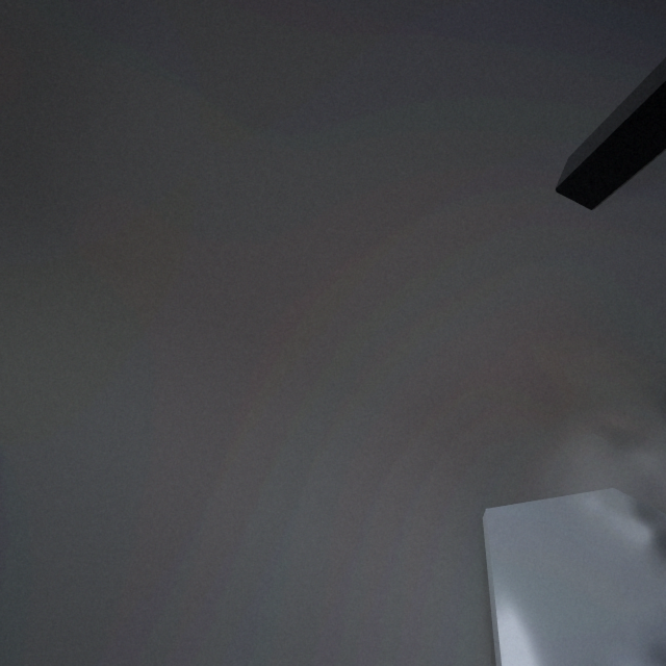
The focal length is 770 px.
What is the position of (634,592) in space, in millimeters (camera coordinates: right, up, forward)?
(188, -162, 483)

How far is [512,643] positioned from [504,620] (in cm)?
1.4

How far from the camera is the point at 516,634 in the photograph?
0.49 metres

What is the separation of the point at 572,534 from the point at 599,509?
0.084 ft

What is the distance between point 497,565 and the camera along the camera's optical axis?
50.3cm

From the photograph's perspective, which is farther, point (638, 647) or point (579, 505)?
point (579, 505)

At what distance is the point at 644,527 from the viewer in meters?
0.51

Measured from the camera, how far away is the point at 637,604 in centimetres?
47.8

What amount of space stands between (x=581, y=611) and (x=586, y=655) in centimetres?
2.6

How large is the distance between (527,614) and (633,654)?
2.55 inches

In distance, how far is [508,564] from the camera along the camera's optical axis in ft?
1.64

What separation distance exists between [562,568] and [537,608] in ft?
0.10

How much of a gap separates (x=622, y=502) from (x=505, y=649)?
0.403ft

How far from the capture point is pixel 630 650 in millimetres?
470

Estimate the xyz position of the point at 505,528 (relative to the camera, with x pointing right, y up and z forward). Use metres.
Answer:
(0.113, -0.128, 0.506)

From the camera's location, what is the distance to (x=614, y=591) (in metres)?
0.48

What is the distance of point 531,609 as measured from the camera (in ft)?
1.61

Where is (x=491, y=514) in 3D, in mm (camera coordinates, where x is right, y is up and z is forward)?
(105, -120, 510)

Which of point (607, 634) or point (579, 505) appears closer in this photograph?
point (607, 634)

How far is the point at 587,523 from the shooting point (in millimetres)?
501

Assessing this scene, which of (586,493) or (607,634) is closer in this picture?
(607,634)
